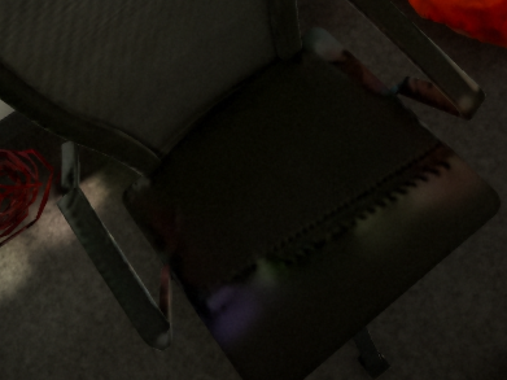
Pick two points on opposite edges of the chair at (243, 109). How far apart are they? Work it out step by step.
Actual size ≈ 57.6 cm
Endpoints: (75, 234), (389, 1)
Size in pixels = √((389 − 75)² + (234 − 1)²) = 391 px
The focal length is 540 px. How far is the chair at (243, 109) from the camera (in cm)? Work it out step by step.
Distance = focal length × actual size ÷ size in pixels = 540 × 57.6 ÷ 391 = 79.5 cm
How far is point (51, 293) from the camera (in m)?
1.448
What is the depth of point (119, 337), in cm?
137.3
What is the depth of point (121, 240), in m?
1.450
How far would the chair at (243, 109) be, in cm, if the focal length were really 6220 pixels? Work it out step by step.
Distance = focal length × actual size ÷ size in pixels = 6220 × 57.6 ÷ 391 = 916.3 cm
